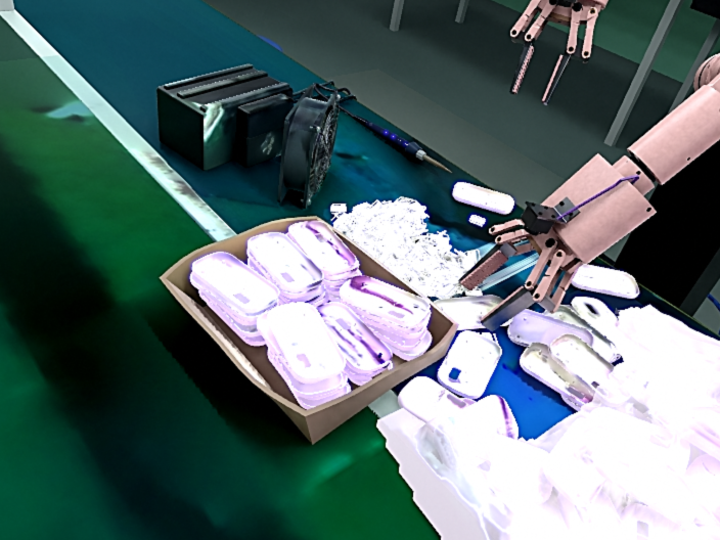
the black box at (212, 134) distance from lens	79.0 centimeters
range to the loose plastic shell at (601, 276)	77.6 centimeters
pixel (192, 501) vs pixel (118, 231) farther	Pixel (118, 231)
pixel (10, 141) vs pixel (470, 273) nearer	Pixel (470, 273)
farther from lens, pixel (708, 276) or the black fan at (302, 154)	Pixel (708, 276)
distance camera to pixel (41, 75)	94.0 centimeters
